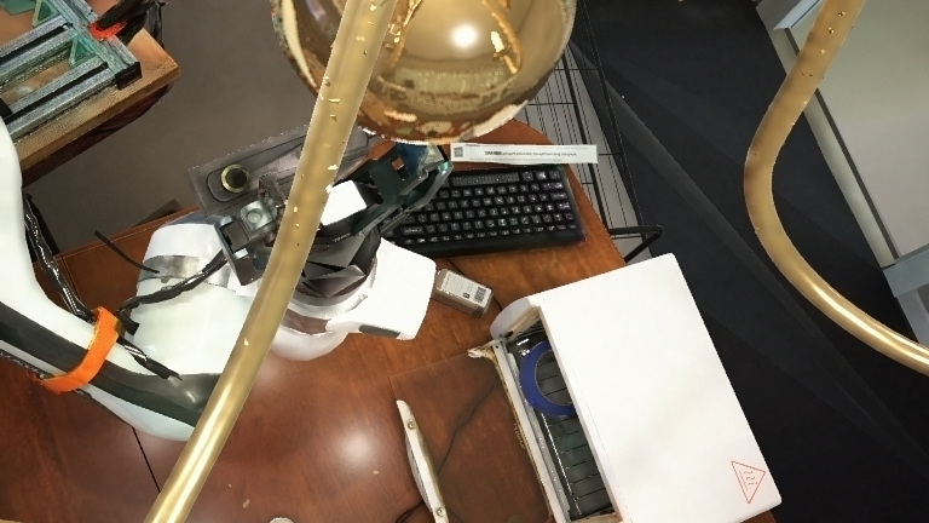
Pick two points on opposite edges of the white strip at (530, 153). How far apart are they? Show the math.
Physical size ≈ 25.4 cm
Edges: (451, 152), (598, 155)
Size in pixels = sqrt((598 - 451)^2 + (155 - 152)^2) = 147 px
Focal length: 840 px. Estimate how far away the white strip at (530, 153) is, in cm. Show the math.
Distance = focal length * physical size / size in pixels = 840 * 25.4 / 147 = 145.1 cm
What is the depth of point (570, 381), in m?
1.034
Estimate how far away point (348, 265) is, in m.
0.566
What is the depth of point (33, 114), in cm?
107.3
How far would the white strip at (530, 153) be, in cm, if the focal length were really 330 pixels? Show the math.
Distance = focal length * physical size / size in pixels = 330 * 25.4 / 147 = 57.0 cm
